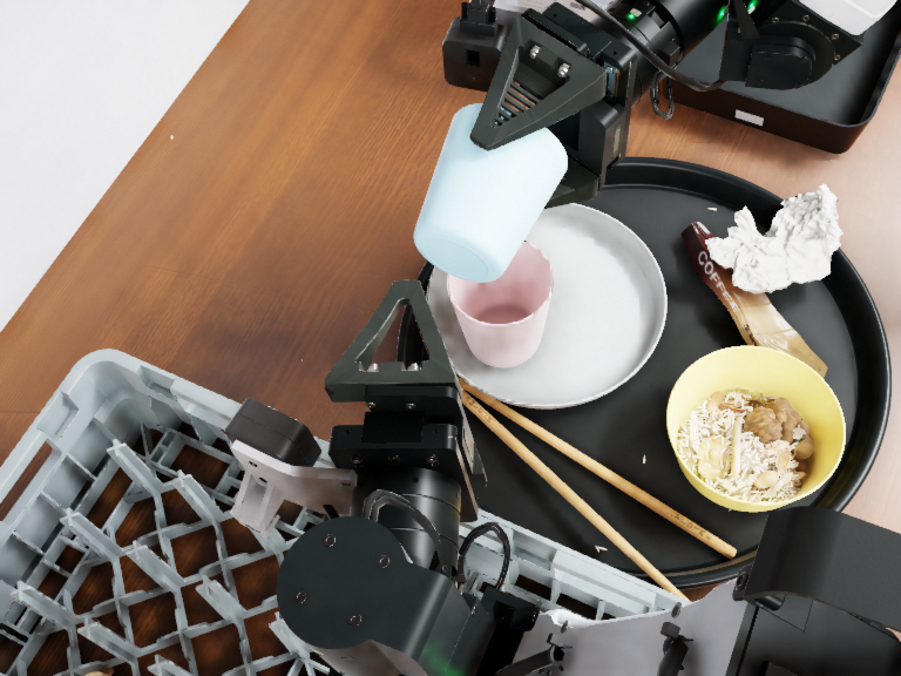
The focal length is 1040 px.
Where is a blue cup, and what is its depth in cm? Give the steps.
Pixel: (490, 208)
Opposite edges: (458, 277), (510, 142)
Apparent size = √((510 − 458)² + (277 − 142)²) = 145 px
Real size ≈ 8.6 cm
Depth = focal length × real size ÷ apparent size = 1040 × 8.6 ÷ 145 = 61.7 cm
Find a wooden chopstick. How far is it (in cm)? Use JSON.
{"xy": [541, 434], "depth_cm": 76.4}
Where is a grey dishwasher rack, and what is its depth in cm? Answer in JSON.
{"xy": [51, 505], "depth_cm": 75.0}
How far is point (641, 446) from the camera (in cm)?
76.0
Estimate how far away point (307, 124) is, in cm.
94.1
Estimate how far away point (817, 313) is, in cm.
80.2
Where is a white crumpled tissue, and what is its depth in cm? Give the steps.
Pixel: (808, 236)
Opposite edges: (716, 262), (838, 227)
Apparent size = √((838 − 716)² + (262 − 227)²) = 127 px
Real size ≈ 9.6 cm
Depth = focal length × real size ÷ apparent size = 1040 × 9.6 ÷ 127 = 78.6 cm
